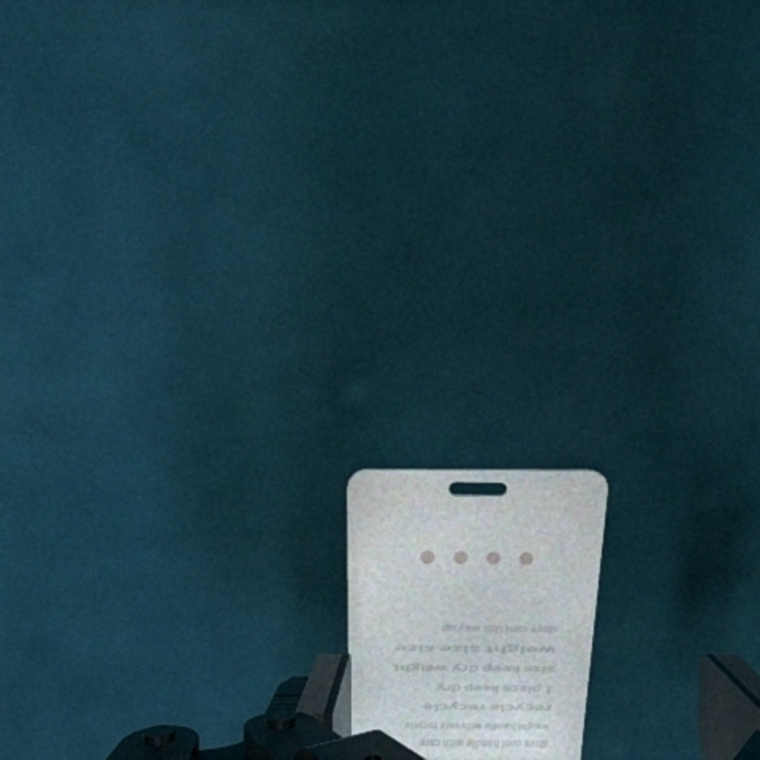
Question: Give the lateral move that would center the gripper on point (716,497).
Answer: right by 1.7 in

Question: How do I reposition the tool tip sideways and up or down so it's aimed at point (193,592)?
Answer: left by 2.9 in and up by 0.8 in

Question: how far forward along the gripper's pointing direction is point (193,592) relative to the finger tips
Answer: 0.5 in

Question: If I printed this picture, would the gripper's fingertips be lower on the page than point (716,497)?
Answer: yes

